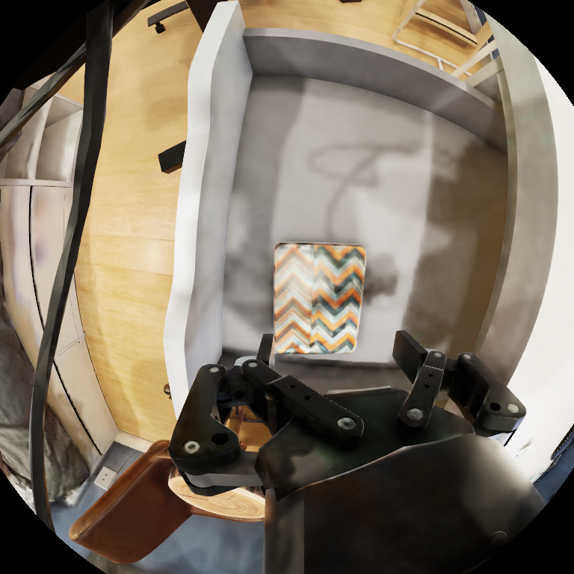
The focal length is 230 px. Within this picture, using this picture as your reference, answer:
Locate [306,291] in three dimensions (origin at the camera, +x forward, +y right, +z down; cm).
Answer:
(20.2, 1.7, 0.4)

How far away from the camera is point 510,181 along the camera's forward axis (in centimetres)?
9.8

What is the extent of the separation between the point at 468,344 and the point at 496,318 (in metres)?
0.178

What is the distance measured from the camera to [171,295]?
0.139 meters

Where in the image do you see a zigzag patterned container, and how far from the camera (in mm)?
(324,305), 205 mm

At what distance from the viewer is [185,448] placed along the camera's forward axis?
0.186 feet

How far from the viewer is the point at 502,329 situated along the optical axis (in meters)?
0.097

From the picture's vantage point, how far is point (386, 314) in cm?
22.3

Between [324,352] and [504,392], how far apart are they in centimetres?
16.6

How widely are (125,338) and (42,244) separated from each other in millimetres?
609

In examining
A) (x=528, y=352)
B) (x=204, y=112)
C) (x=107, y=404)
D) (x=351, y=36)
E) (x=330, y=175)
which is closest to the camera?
(x=528, y=352)

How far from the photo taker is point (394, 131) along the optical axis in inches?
6.88

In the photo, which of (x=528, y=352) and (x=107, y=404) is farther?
(x=107, y=404)

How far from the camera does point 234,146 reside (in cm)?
17.2

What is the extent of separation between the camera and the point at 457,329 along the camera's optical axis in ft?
0.750

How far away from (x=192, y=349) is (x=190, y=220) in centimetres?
8.6

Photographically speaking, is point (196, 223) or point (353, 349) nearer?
point (196, 223)

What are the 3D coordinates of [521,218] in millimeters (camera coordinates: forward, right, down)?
(85, 140, -41)
